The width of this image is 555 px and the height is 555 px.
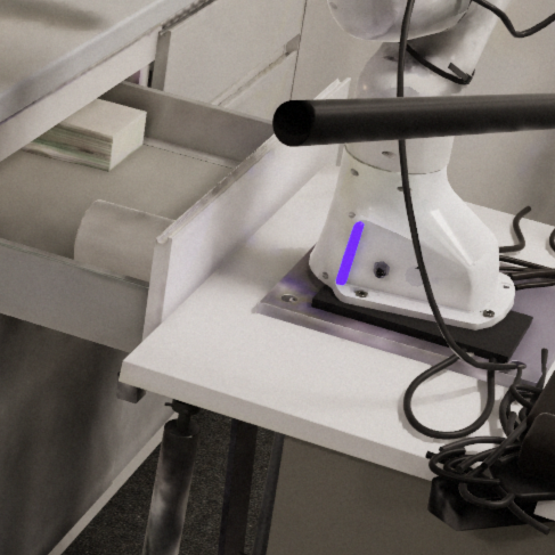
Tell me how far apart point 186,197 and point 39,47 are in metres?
0.288

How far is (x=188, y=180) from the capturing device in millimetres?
2346

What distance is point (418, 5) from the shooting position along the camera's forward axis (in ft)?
5.849

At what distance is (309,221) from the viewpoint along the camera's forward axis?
7.087ft

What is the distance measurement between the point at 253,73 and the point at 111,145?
0.628m

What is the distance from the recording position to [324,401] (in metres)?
1.794

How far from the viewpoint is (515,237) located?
7.223 ft

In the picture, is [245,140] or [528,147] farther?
[528,147]

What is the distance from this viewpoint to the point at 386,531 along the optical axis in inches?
72.68

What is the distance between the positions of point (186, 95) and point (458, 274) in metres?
0.754

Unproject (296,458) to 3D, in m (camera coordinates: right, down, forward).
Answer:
(0.019, 0.180, 1.852)

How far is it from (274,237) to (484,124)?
3.276 feet

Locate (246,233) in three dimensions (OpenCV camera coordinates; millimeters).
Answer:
(-35, -50, 2103)

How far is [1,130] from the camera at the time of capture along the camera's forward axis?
2.058 metres

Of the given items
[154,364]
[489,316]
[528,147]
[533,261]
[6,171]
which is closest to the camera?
[154,364]

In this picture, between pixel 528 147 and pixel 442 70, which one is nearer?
pixel 442 70

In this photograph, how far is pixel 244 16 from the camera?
106.81 inches
